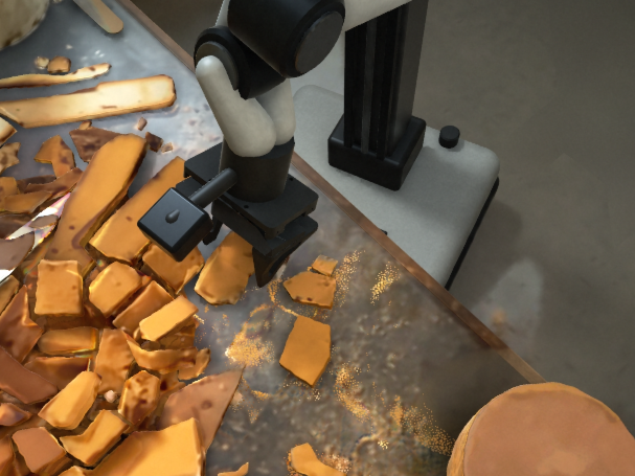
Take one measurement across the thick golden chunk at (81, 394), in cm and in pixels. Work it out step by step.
True size ≈ 5.6 cm
Edges: (51, 425), (101, 375)
Apparent size = √((101 - 51)² + (425 - 375)²) = 71 px
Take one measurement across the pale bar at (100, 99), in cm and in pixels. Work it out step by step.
True size ≈ 18.8 cm
Edges: (2, 115), (174, 88)
Apparent size = √((174 - 2)² + (115 - 88)²) = 174 px
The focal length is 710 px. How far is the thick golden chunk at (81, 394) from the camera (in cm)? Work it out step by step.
Distance = focal length × true size / apparent size = 710 × 5.6 / 71 = 56.0 cm
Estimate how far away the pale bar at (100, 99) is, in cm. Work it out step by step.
Distance = focal length × true size / apparent size = 710 × 18.8 / 174 = 76.7 cm
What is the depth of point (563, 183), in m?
1.639
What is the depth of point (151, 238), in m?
0.537
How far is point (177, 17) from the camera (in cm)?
192.2
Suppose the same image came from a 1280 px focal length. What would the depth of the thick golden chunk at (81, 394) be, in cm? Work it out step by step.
Distance = focal length × true size / apparent size = 1280 × 5.6 / 71 = 101.0 cm
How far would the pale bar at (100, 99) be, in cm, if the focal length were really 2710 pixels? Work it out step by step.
Distance = focal length × true size / apparent size = 2710 × 18.8 / 174 = 292.8 cm
